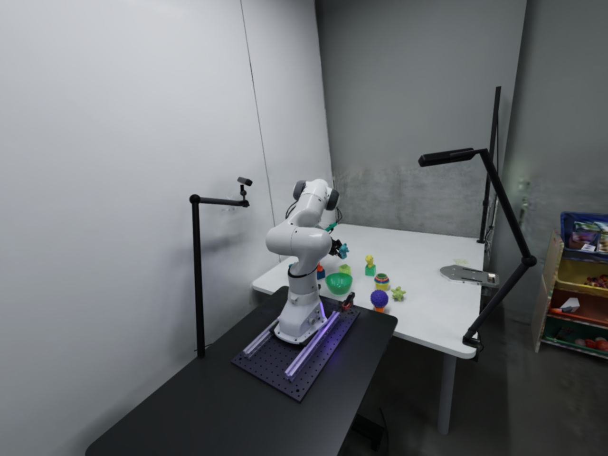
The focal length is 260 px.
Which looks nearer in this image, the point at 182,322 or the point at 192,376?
the point at 192,376

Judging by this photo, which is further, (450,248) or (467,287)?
(450,248)

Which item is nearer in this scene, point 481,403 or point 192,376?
point 192,376

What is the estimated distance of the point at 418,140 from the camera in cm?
193.5

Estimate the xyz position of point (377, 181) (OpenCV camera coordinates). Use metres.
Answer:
(0.629, -0.399, 2.213)

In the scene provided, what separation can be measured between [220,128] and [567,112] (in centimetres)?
201.7

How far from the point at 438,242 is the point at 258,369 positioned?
5.296ft

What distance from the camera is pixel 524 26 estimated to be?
5.000ft

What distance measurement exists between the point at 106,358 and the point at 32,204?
64.1 cm

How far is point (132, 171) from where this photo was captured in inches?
41.21

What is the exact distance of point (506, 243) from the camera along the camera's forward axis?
1932 millimetres

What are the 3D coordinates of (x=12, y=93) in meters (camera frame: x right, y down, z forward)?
(-0.862, -0.397, 0.768)

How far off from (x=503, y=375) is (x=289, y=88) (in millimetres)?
2245

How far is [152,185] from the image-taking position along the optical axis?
1115 millimetres

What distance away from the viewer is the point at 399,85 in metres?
1.887

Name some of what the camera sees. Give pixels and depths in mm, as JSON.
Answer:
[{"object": "grey plate", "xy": [458, 274], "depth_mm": 1473}]

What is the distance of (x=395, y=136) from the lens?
2.015 m

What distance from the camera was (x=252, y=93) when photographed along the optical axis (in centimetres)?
150.9
